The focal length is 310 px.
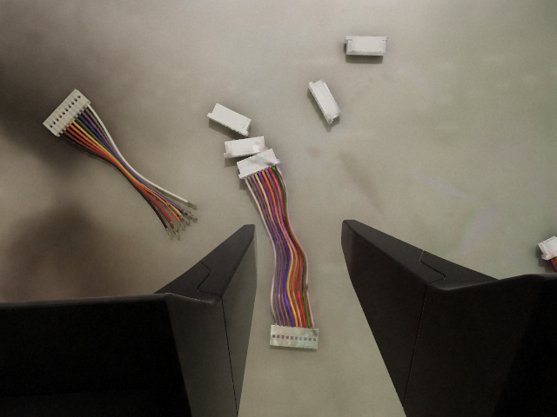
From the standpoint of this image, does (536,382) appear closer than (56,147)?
Yes

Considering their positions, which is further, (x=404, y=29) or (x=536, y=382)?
(x=404, y=29)

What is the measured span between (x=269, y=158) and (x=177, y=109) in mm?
59

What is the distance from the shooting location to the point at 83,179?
17.1cm

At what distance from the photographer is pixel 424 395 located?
66 mm

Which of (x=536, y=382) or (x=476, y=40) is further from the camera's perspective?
(x=476, y=40)

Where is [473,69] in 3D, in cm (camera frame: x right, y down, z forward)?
(10.7, -7.7, 16.9)

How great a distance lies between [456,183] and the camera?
0.556ft

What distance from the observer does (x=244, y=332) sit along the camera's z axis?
83 mm

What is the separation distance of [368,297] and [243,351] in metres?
0.038

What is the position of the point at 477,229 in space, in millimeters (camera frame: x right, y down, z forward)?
(109, 12, 170)

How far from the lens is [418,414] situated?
0.069 meters

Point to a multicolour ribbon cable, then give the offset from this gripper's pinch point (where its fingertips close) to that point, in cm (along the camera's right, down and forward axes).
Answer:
[64,118], offset (-12.3, -5.9, 5.4)

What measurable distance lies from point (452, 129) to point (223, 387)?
0.171 metres

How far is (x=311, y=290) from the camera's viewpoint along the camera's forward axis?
170mm

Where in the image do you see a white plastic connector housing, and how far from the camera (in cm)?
[238,123], 16.5 cm

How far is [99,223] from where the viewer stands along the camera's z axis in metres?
0.171

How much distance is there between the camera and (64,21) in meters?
0.171

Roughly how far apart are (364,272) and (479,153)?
126 millimetres
